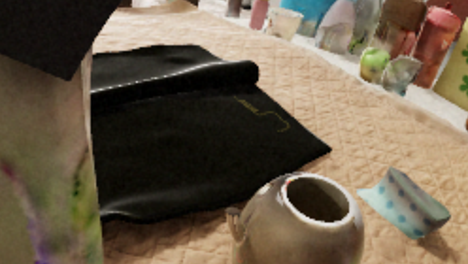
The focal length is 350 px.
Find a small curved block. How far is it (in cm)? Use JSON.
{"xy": [416, 204], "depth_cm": 31.3}
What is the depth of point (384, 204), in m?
0.335
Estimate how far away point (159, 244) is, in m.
0.244
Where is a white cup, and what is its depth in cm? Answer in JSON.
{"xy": [278, 19], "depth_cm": 66.1}
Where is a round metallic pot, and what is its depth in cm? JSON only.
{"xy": [282, 249], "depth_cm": 18.4}
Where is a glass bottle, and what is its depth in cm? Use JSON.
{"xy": [361, 29], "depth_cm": 79.8}
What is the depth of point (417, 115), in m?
0.501
